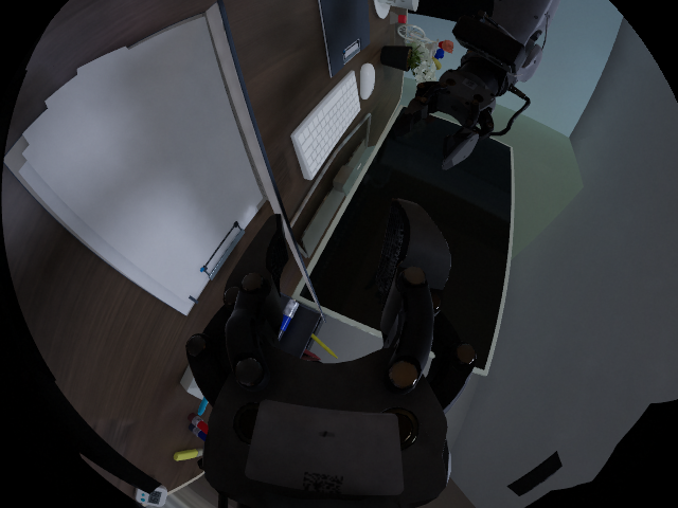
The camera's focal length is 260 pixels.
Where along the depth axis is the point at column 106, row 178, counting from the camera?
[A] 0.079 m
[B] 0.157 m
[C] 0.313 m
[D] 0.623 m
B
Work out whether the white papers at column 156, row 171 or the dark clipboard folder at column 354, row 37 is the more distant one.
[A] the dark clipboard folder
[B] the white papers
A
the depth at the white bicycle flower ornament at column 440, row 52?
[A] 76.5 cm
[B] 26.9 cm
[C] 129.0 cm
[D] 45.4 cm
A
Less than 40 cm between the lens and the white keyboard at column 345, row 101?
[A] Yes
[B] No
B
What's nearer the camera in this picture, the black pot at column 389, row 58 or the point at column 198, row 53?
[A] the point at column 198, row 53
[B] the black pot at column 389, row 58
A
